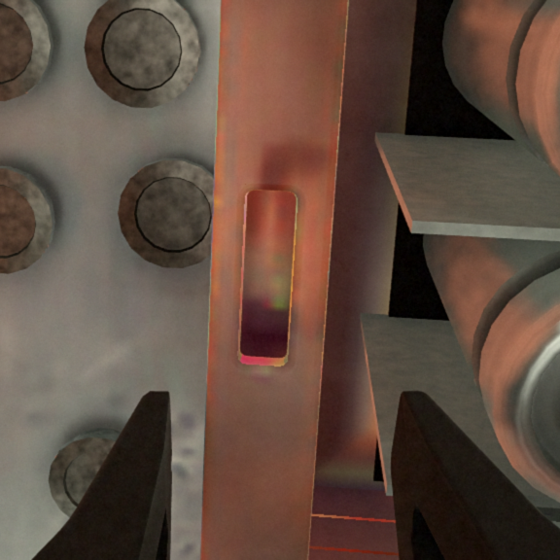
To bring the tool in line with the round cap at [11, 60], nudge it left.
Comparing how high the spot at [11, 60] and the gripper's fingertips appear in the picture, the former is higher.
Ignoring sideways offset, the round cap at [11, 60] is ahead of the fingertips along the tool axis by 10.1 cm.
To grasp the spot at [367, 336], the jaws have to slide right.
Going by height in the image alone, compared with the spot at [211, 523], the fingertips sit higher.
